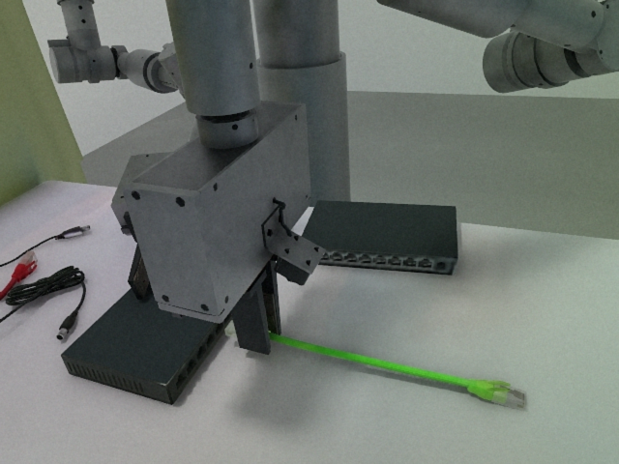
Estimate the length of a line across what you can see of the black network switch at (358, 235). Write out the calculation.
Physical span ≈ 15.6 cm
Endpoints: (302, 232), (457, 241)
Span in the image = √((457 - 302)² + (241 - 232)²) = 155 px
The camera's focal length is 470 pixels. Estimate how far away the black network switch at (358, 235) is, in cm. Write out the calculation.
Distance from the camera = focal length · physical span / span in the image = 470 · 15.6 / 155 = 47.3 cm
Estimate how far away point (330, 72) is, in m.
0.75
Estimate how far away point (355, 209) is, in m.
0.52
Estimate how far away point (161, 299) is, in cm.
27.4
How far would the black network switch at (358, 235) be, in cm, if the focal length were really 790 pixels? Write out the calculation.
Distance from the camera = focal length · physical span / span in the image = 790 · 15.6 / 155 = 79.5 cm
